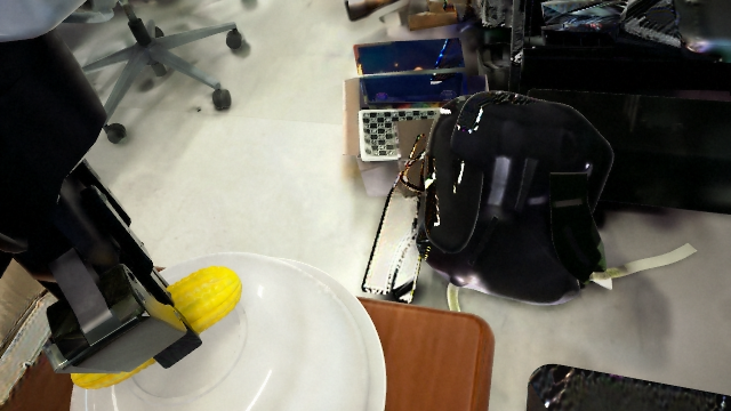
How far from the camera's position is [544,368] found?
0.37m

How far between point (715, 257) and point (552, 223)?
0.46m

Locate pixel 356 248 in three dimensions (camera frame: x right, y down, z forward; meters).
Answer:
(-0.023, 0.113, 1.365)

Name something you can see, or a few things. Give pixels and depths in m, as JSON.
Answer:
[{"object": "yellow corn cob", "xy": [205, 291], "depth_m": 0.256}, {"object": "black rucksack", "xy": [548, 168], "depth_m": 1.028}, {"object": "office chair", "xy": [144, 55], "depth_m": 1.868}]

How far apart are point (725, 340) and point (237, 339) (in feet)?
3.78

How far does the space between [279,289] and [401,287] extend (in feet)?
3.22

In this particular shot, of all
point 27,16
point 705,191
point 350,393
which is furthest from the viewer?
point 705,191

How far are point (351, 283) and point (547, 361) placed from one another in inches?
19.09

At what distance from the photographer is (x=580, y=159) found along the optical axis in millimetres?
1050

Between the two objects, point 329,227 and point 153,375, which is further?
point 329,227

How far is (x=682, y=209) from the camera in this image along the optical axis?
1.30m

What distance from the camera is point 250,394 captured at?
266mm

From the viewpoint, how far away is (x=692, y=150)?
116.4 cm

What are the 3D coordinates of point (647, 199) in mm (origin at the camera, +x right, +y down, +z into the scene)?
(701, -16, 1291)

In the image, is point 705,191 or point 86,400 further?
point 705,191

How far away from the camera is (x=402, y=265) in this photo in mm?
1309

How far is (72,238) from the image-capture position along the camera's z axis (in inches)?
6.38

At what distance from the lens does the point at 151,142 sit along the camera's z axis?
5.880ft
